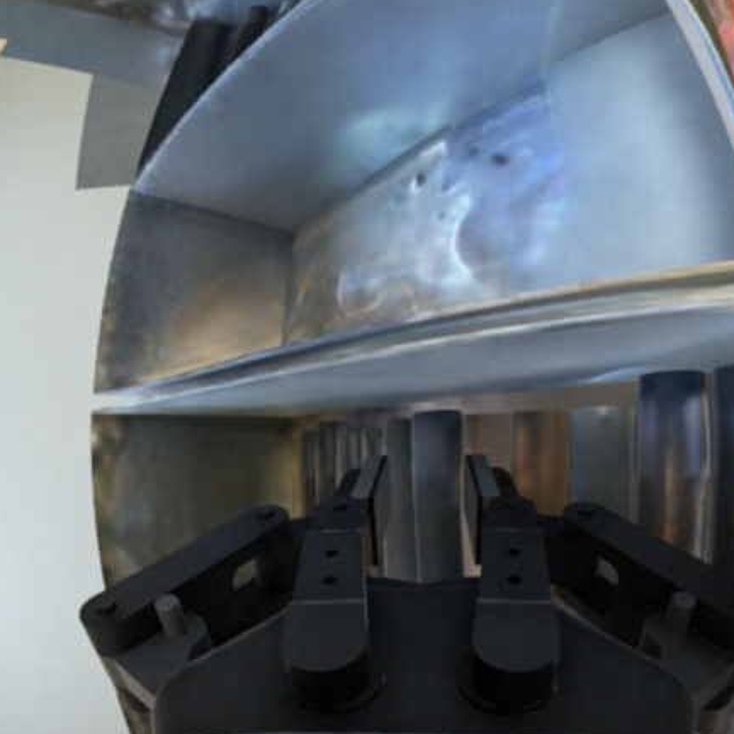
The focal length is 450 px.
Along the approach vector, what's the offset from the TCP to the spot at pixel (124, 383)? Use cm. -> 8.4
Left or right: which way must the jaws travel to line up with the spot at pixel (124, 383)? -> left
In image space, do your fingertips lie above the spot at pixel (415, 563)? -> yes
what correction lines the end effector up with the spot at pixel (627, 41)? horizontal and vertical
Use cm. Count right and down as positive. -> [7.5, -16.6]
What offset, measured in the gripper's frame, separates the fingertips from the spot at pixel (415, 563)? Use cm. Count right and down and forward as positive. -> [-0.5, 4.3, 1.9]
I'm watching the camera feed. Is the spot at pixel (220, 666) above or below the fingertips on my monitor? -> below
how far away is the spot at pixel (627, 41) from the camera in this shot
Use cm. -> 12.0
